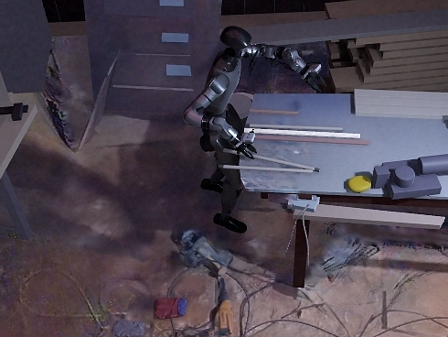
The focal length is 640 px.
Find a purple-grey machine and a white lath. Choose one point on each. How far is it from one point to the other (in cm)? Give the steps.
Purple-grey machine: at (404, 186), depth ≈ 277.6 cm
White lath: at (317, 134), depth ≈ 309.0 cm
Gap in the image plane ≈ 40.6 cm
Depth gap = 309.0 − 277.6 = 31.4 cm
Straight-line distance = √(gap in the image plane² + depth gap²) = √(40.6² + 31.4²) = 51.3 cm
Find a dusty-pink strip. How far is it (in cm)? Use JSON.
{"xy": [362, 143], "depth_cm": 304.4}
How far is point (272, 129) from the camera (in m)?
3.135
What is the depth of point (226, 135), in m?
2.916
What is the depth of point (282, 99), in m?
3.288
